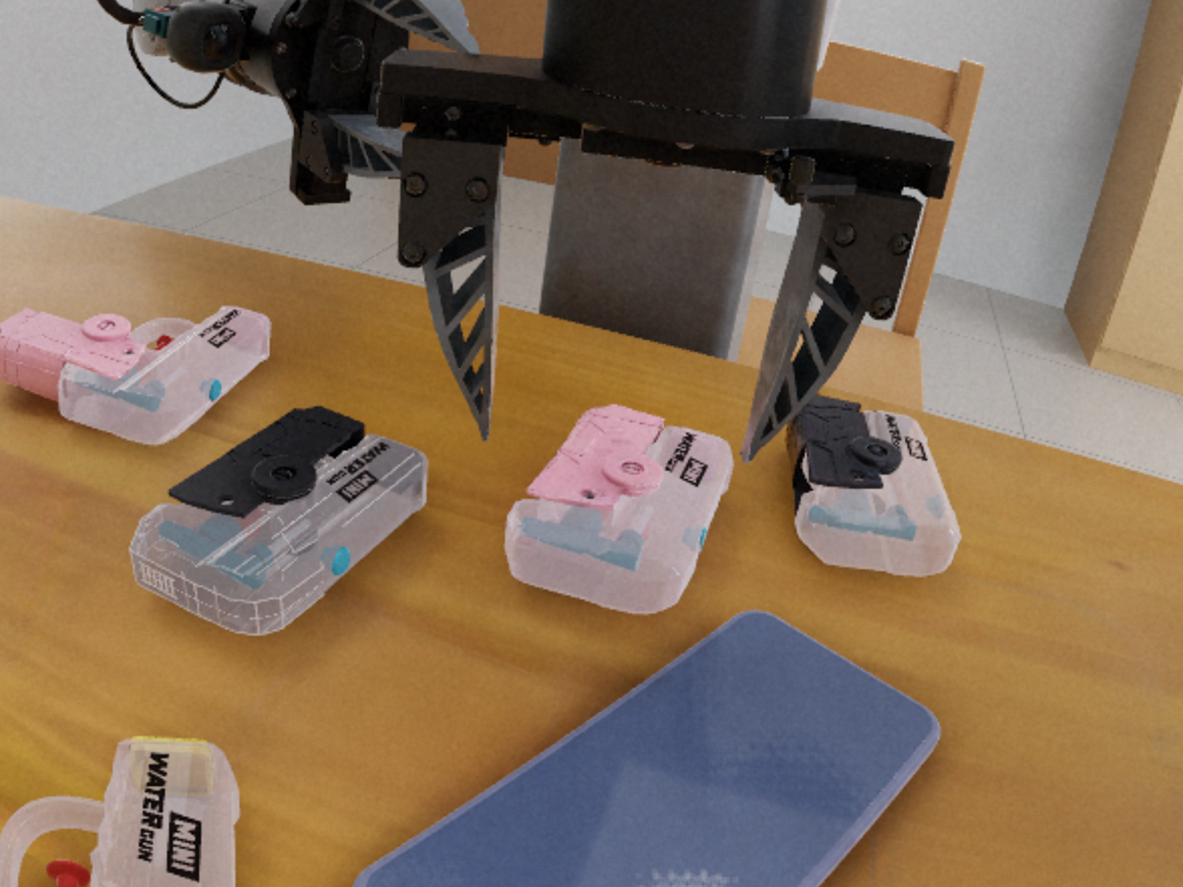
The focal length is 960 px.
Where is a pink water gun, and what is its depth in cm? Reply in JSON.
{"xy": [604, 495], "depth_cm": 30.6}
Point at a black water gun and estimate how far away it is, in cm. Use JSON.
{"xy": [892, 511], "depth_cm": 32.7}
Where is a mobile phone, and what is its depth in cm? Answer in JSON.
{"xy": [650, 871], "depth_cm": 20.3}
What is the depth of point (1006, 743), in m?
0.27
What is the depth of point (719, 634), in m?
0.28
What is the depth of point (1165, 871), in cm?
22.3
